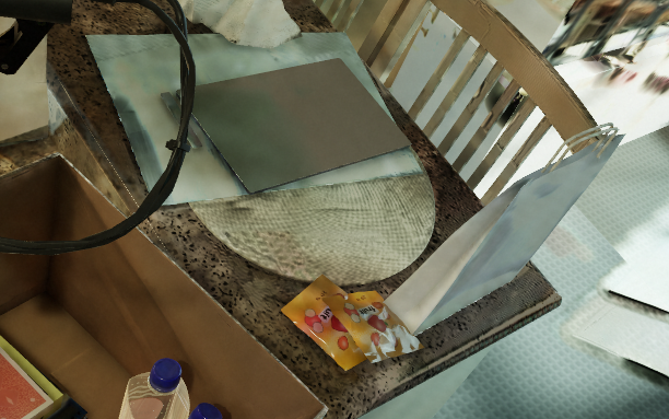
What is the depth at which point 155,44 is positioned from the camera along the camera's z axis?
1.307 metres

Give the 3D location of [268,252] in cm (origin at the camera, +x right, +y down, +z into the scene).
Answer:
(-8.3, 5.5, 112.6)

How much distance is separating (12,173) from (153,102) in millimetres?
354

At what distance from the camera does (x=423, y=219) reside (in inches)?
49.54

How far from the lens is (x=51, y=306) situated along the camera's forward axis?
3.648 ft

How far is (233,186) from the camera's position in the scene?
3.849 feet

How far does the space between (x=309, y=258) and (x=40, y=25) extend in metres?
0.610

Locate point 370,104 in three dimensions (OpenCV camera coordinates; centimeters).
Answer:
(5.6, -16.2, 136.4)

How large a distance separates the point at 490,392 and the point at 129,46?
1458 mm

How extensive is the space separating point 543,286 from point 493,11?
520 mm

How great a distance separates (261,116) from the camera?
1265mm

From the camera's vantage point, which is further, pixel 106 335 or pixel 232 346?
pixel 106 335

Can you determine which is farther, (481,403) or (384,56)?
(481,403)

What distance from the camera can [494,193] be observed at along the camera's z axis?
61.77 inches

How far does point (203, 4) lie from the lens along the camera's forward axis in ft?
4.472

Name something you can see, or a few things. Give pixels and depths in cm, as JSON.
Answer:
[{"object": "snack packet", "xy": [397, 339], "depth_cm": 108.4}, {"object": "white paper bag", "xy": [494, 264], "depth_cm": 108.3}, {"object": "flat rectangular slab", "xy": [266, 114], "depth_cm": 127.1}, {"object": "round woven placemat", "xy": [329, 244], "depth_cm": 116.8}, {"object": "wooden chair", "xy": [465, 14], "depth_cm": 154.6}, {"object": "crumpled white paper", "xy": [231, 13], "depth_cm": 137.0}]

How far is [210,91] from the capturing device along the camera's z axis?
126.4 centimetres

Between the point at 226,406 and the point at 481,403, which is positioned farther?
the point at 481,403
